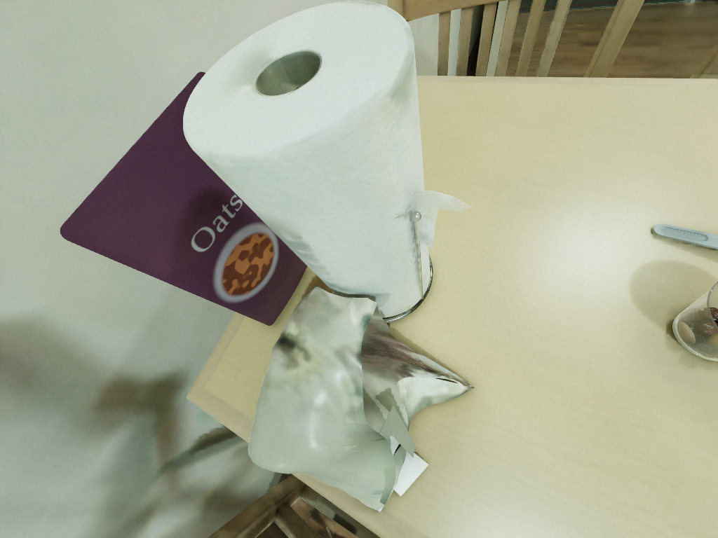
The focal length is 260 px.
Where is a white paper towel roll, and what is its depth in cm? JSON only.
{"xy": [317, 196], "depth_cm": 14.6}
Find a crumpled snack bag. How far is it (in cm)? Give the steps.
Position in the image: (332, 354)
Endpoints: (271, 356), (412, 440)
Size in pixels = √((412 - 271)² + (440 - 356)²) = 164 px
True size ≈ 17.1 cm
Depth = focal length · true size / size in pixels = 260 · 17.1 / 164 = 27.1 cm
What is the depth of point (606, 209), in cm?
36.5
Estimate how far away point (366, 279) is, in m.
0.249
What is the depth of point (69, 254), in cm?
29.3
